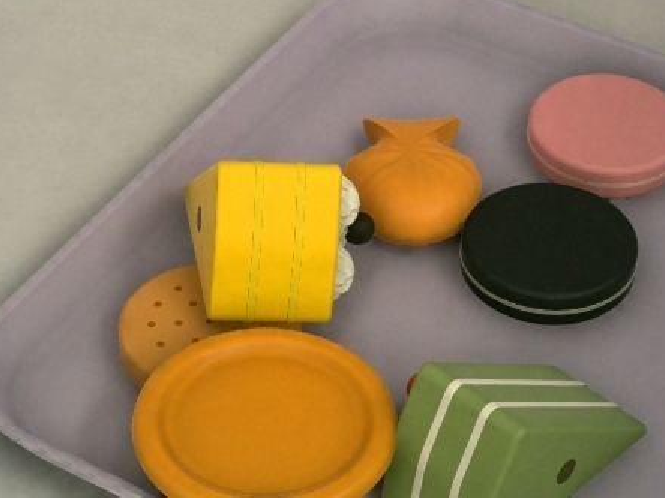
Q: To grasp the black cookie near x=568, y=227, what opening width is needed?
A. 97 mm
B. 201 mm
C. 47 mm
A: C
